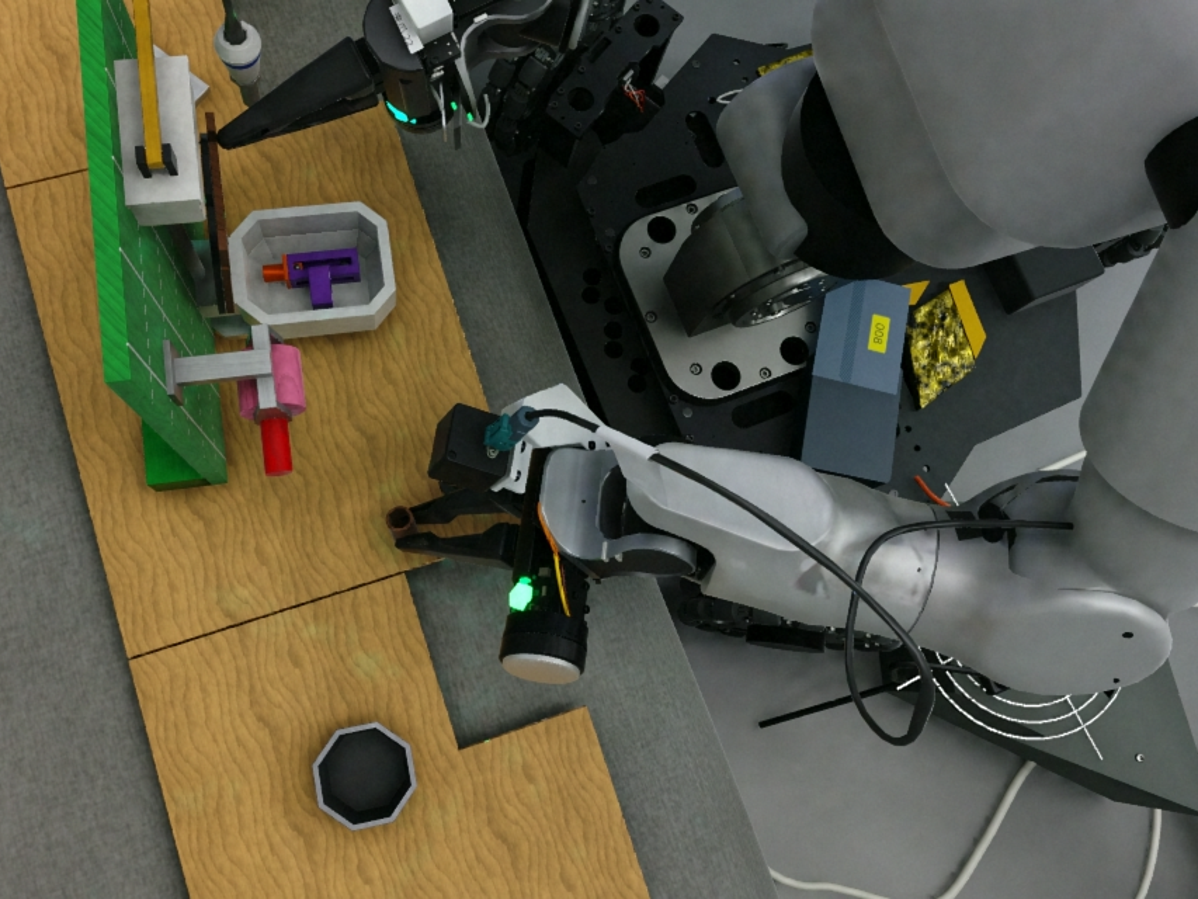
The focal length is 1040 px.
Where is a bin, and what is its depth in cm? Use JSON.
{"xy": [367, 769], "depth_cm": 59.4}
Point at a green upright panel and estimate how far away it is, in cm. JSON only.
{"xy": [202, 280], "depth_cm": 58.8}
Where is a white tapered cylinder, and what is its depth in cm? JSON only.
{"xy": [243, 61], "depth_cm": 48.7}
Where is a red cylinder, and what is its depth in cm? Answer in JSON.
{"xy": [271, 438], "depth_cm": 50.0}
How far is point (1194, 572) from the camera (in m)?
0.404
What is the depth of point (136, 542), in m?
0.609
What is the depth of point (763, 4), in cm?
116.4
